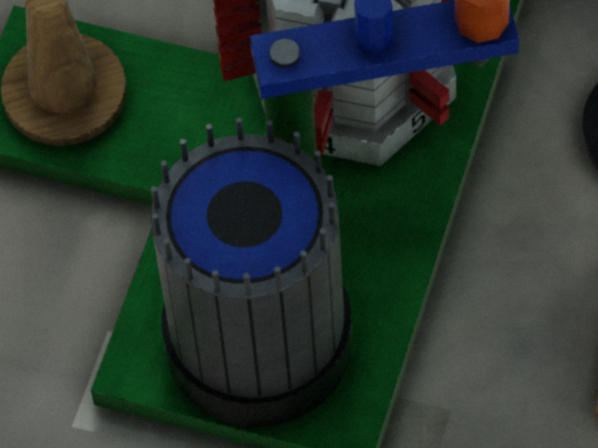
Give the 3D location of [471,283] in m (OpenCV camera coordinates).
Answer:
(0.076, 0.026, 1.273)

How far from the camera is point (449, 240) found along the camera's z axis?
4.213 feet

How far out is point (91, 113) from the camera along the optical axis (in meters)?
1.299

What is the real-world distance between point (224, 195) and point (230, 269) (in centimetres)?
3.4

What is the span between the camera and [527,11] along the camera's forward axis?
1341mm

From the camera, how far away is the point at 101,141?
4.262ft

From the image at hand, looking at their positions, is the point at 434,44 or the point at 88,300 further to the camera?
the point at 88,300

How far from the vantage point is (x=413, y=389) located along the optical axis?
1250 mm

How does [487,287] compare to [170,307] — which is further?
[487,287]

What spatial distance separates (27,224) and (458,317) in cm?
19.7

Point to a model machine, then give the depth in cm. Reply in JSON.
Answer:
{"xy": [318, 358], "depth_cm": 120.3}

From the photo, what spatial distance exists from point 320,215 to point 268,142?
3.9 cm

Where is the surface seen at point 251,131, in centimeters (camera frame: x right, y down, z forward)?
(-2.1, -4.1, 129.8)

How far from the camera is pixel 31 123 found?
4.258 feet

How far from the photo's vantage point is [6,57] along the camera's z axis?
4.338ft

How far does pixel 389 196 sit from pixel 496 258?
0.055 meters

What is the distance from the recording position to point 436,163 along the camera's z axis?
4.222 ft
